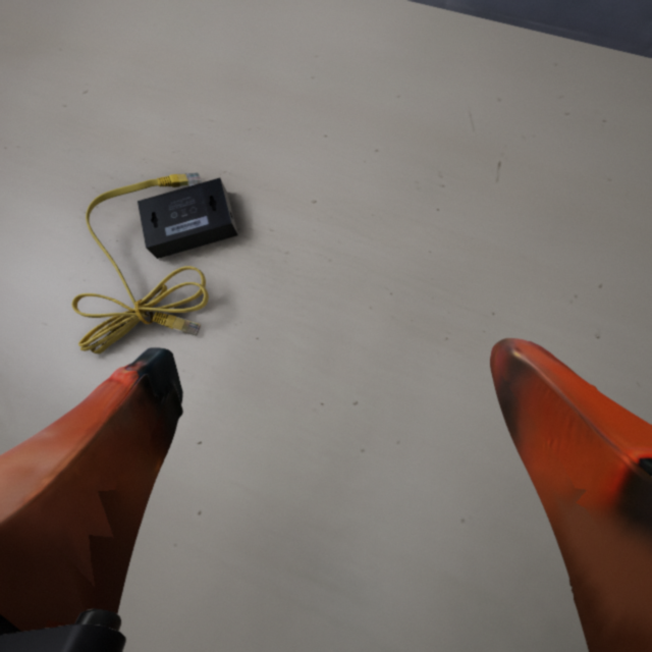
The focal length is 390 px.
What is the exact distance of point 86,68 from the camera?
45.4cm

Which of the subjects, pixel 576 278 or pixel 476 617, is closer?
pixel 476 617

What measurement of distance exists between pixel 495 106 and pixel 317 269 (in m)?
0.261

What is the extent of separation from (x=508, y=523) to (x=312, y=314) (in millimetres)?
231

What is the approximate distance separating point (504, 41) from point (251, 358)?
0.444 meters

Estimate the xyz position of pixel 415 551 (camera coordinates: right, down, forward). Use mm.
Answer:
(69, 173, 300)

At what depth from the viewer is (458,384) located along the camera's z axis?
1.092ft

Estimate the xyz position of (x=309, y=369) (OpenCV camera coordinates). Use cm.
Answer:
(-1.5, 3.8, 34.3)

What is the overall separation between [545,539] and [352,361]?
200 millimetres

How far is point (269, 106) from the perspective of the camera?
1.395 ft

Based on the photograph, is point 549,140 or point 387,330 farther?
point 549,140

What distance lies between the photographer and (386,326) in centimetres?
35.0

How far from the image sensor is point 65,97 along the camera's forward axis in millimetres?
443

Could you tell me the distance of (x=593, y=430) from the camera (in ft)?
0.268

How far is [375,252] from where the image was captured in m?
0.371

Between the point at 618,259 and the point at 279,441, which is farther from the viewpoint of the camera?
the point at 618,259

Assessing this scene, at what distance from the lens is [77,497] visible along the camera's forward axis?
0.240ft
